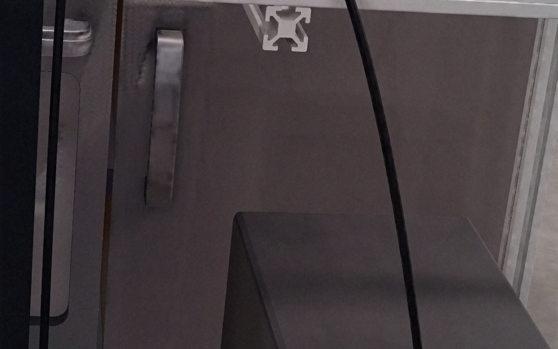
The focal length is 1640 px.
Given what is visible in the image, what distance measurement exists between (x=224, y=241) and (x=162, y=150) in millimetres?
121

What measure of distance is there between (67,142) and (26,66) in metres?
0.388

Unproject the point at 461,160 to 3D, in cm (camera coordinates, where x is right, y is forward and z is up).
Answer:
(16.1, 143.7, 1.3)

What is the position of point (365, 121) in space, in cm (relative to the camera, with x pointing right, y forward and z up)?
(7.5, 141.2, 4.6)

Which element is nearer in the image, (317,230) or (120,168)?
(317,230)

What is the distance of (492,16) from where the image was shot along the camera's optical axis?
1.388m

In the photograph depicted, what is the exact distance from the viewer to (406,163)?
4.699 ft

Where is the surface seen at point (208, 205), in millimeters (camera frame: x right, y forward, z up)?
(-61, 1425, -27)

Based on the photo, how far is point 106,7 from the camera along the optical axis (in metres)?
1.341

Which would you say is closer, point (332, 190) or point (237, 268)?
point (237, 268)

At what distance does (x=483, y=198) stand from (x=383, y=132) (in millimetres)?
764

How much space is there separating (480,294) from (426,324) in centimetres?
5.9

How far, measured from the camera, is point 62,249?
4.725ft

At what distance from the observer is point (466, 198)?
57.19 inches

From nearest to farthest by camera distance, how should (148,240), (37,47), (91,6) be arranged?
(37,47) < (91,6) < (148,240)

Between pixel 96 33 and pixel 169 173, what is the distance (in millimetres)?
131

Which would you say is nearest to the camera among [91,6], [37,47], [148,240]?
[37,47]

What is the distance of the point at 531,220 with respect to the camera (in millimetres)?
1131

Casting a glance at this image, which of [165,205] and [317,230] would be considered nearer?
[317,230]

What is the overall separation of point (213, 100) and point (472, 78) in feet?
0.734

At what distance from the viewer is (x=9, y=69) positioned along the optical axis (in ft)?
3.334

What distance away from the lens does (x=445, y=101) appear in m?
1.413

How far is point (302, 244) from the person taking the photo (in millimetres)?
1019
